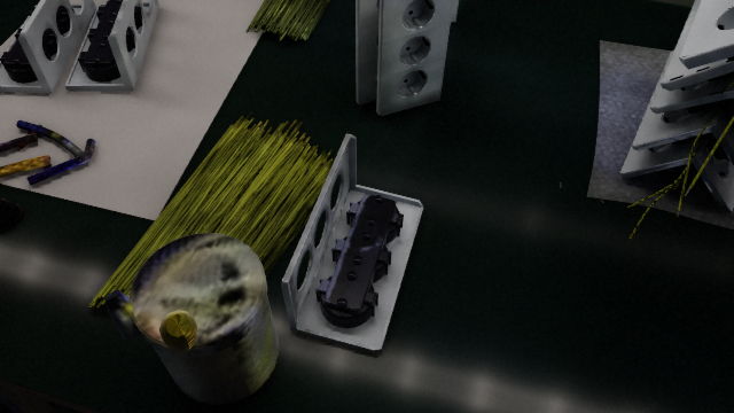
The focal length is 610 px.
* **the white shell located at (53, 45) vs the spot at (26, 202) closest:** the spot at (26, 202)
* **closer to viewer the spot at (326, 236) vs the round holder located at (180, 271):** the round holder located at (180, 271)
* **the socket assembly located at (122, 37) distance to camera:** 72.9 cm
* **the spot at (61, 61) z-depth:** 78.4 cm
* **depth reading for the spot at (321, 5):** 87.8 cm
